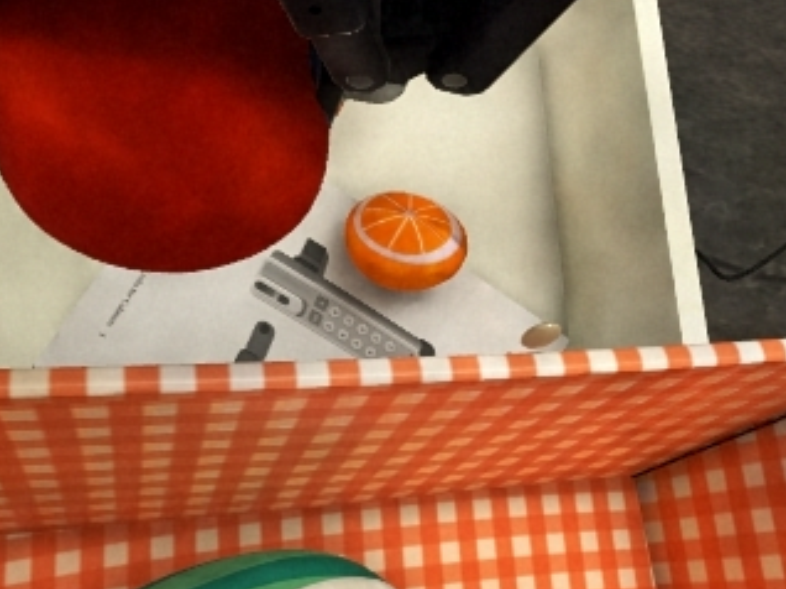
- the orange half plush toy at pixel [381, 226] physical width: 5.6 centimetres
